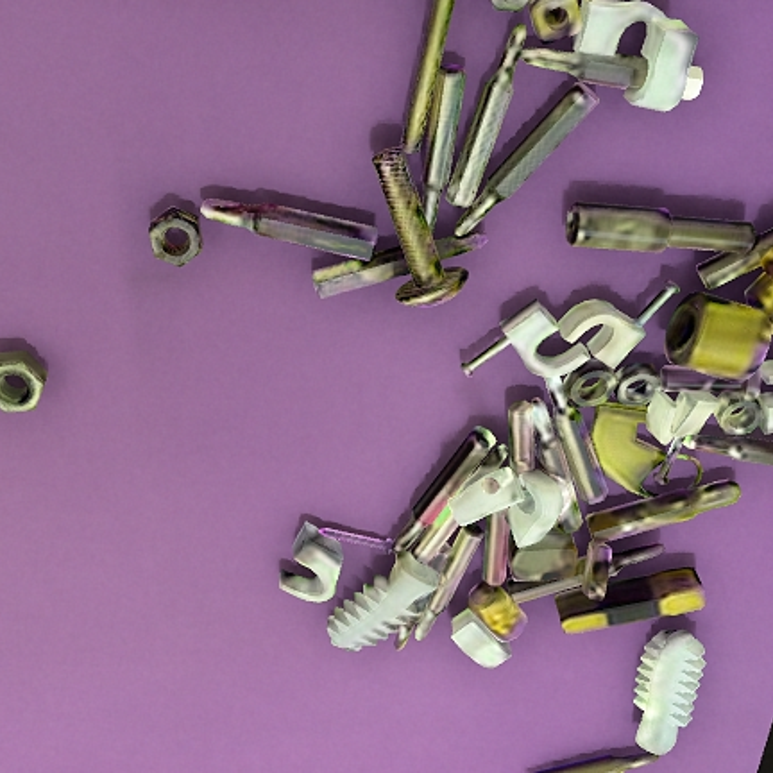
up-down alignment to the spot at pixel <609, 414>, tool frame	2.5 centimetres down
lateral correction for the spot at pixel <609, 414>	Right
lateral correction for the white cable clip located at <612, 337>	Right
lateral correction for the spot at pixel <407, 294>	Right
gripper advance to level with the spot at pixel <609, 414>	9.9 centimetres
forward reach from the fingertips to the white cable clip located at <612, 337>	9.5 centimetres
